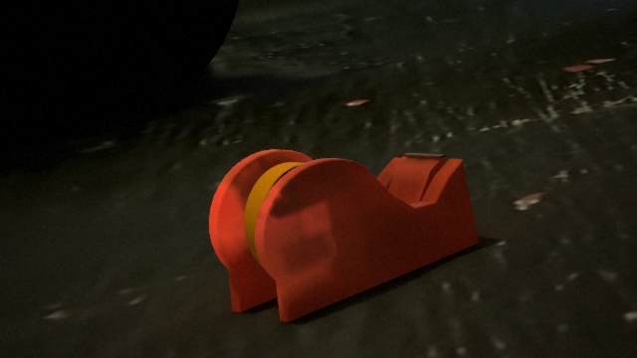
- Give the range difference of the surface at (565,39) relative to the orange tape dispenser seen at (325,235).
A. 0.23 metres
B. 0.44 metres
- B. 0.44 metres
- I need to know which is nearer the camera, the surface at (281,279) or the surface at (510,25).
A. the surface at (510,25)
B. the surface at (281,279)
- B. the surface at (281,279)
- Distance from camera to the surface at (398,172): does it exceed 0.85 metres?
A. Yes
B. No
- B. No
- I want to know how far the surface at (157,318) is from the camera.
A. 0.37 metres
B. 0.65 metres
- B. 0.65 metres
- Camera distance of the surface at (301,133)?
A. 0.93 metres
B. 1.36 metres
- A. 0.93 metres
